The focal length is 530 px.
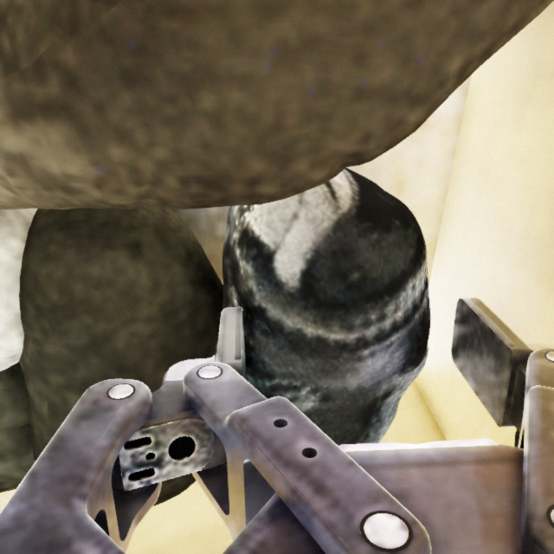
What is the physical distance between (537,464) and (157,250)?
113 millimetres

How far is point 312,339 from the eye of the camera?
15.5 centimetres

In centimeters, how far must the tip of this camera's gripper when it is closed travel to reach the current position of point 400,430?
17.8

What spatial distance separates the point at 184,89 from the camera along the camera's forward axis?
0.09 m

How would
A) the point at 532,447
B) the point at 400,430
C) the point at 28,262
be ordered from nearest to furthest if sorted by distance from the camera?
the point at 532,447, the point at 28,262, the point at 400,430

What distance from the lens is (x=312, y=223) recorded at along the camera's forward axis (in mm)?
151

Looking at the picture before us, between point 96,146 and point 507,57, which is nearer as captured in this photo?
point 96,146

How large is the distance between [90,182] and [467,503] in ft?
0.30

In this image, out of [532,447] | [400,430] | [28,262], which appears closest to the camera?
[532,447]

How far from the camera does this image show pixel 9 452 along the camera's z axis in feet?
0.59

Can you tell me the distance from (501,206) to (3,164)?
0.508ft

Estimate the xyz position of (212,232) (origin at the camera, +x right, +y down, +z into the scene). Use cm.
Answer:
(-2.4, -1.7, 20.0)

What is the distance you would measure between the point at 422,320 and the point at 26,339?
12.2cm

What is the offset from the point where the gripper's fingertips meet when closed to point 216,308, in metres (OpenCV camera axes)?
(-0.043, -0.004, 0.010)

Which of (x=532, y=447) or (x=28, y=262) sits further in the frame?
(x=28, y=262)

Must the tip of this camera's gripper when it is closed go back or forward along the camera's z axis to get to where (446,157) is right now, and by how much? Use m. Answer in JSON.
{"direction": "forward", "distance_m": 0.036}

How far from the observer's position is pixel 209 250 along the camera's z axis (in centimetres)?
20.7

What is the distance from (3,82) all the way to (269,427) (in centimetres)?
8.2

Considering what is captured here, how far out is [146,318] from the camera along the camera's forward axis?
155 millimetres

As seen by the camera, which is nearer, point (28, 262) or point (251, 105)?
point (251, 105)

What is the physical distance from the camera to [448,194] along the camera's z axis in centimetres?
22.3

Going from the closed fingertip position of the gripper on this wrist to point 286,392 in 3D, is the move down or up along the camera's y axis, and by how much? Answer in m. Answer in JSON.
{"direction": "down", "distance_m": 0.021}

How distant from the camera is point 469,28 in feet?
0.31

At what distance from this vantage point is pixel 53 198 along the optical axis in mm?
121

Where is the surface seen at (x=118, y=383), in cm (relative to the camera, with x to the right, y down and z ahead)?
(-3.4, 2.3, 11.4)

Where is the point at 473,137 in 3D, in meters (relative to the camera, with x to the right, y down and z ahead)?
(0.070, -0.050, 0.191)

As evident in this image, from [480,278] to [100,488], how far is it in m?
0.17
